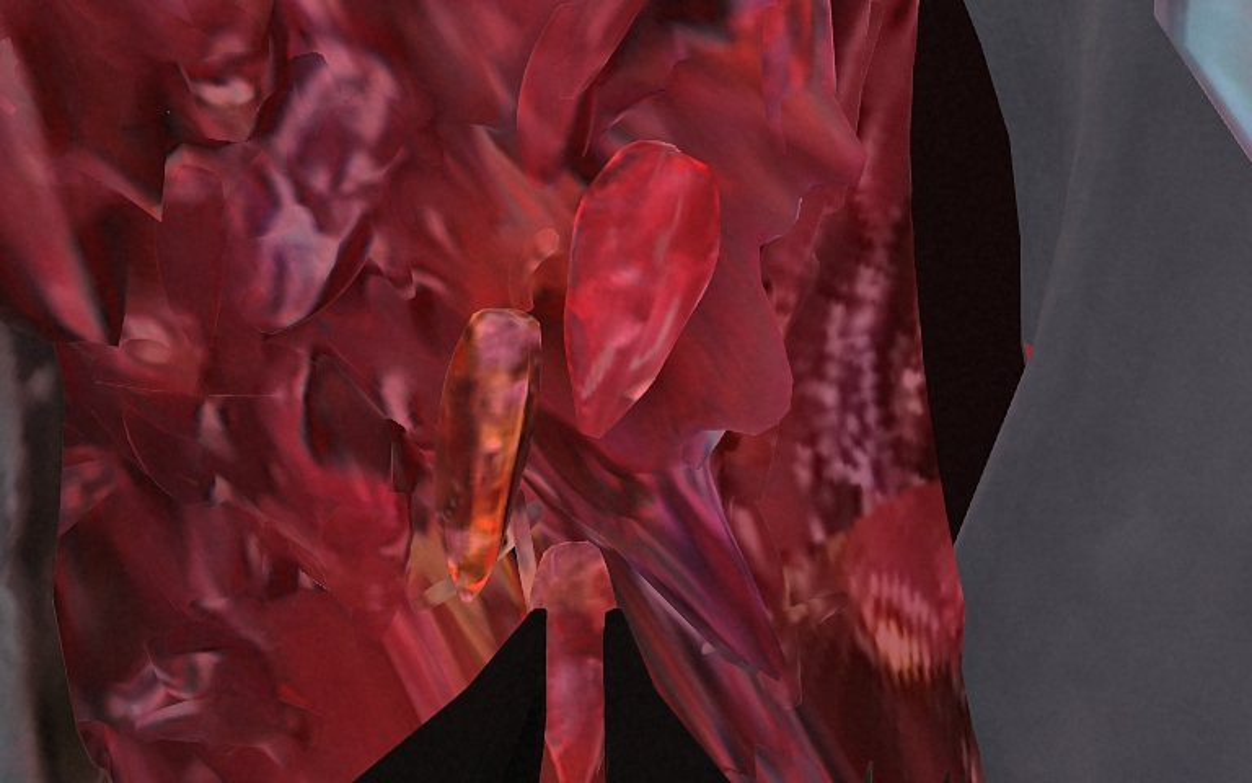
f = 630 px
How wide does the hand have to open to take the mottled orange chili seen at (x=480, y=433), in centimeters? 2 cm
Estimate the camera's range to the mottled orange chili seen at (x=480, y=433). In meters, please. 0.14 m
